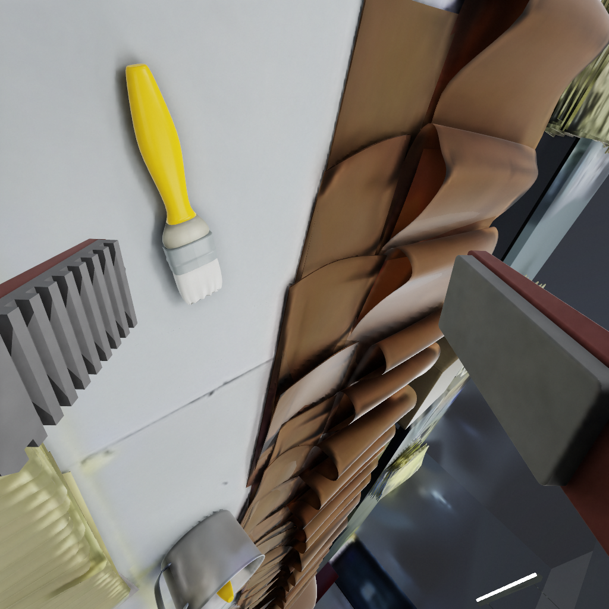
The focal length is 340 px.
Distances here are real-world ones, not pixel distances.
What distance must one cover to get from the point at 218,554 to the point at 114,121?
1.844 ft

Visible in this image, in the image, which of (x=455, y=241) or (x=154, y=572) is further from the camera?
(x=154, y=572)

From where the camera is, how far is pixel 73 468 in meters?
0.28

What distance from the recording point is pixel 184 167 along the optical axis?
0.20m

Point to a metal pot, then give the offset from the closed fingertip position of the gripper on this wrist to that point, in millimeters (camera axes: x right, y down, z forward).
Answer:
(226,550), offset (-111, 365, 429)

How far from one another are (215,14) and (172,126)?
0.180 ft

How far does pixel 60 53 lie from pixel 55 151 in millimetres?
38

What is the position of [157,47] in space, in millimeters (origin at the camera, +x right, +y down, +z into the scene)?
(-66, -116, 155)

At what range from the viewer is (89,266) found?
0.06 metres

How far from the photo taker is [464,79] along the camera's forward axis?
0.991 ft

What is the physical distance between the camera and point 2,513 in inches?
9.16

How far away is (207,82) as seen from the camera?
178mm

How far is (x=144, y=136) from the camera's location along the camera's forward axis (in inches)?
6.45

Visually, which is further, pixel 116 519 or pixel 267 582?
pixel 267 582

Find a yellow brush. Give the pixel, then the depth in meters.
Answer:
[188,258], 0.216 meters

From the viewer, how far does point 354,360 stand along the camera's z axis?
563mm

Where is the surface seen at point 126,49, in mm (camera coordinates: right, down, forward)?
(-77, -110, 148)

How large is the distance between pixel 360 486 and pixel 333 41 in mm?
1125

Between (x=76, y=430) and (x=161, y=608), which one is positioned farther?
(x=161, y=608)
